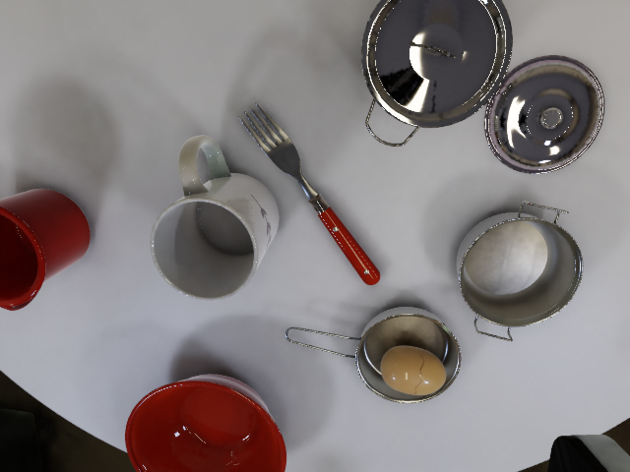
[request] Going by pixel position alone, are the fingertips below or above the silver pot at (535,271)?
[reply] Below
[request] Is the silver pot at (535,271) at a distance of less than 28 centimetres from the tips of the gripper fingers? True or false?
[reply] False
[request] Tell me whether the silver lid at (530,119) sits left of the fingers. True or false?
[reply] False
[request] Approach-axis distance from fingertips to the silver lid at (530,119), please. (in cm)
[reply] 29.8 centimetres
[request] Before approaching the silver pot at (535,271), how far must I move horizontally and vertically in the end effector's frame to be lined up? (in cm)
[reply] 21.0 centimetres to the right, then 7.1 centimetres down
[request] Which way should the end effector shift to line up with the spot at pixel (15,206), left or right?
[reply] Left
